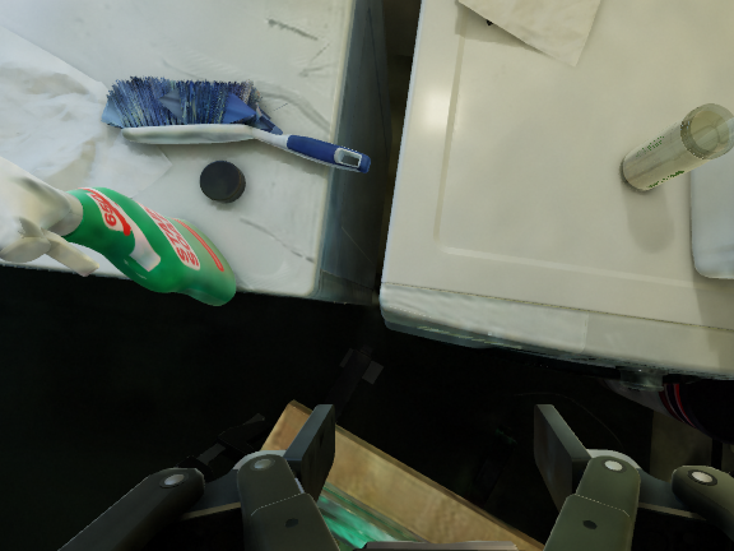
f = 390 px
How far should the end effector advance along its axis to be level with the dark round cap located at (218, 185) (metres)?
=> 0.340 m
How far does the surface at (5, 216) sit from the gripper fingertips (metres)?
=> 0.264 m
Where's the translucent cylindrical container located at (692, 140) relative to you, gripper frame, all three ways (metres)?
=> 0.219 m to the right; 0.151 m up; 0.190 m forward
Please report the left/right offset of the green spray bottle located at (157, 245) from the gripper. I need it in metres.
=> 0.243 m to the left
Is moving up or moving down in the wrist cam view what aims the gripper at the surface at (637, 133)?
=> up
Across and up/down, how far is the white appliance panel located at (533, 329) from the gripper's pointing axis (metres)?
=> 0.110 m to the right; 0.026 m down
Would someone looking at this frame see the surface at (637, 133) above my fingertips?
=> yes
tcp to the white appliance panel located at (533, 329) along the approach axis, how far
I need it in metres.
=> 0.261 m
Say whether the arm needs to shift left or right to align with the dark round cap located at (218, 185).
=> left
